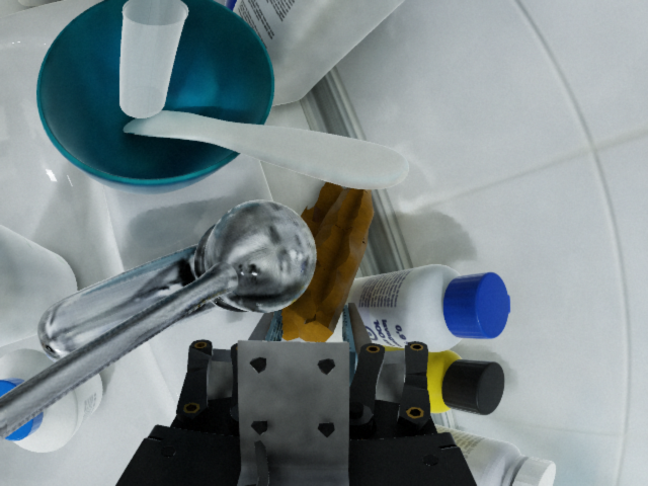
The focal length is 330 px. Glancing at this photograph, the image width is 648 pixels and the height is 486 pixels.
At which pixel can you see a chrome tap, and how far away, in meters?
(265, 259), 0.119 meters

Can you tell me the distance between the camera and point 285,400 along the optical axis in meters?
0.072

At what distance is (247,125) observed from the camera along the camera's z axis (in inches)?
4.95

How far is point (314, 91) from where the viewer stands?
28.7 centimetres

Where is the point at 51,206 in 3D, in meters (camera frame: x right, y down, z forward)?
(-0.280, -0.038, 0.251)

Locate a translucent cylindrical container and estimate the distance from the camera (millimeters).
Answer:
[146,51], 129 millimeters

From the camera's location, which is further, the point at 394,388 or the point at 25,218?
the point at 25,218

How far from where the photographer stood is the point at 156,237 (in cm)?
19.1

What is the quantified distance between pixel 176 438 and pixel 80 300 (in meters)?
0.073

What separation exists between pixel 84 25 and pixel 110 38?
2.5 centimetres

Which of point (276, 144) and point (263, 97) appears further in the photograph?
point (263, 97)

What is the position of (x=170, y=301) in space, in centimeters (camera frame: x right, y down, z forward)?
(-4.4, 1.7, 8.6)

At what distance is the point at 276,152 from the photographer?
102 millimetres

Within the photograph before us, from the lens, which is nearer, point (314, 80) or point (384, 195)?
point (314, 80)

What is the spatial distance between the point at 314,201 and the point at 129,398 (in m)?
0.272

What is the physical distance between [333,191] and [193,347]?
171mm

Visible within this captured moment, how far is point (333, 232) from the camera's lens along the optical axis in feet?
0.706

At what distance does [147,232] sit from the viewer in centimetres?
18.9

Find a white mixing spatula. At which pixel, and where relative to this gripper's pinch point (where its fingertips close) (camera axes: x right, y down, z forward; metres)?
(379, 164), offset (0.023, -0.072, -0.119)

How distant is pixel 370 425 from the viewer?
9.1 cm
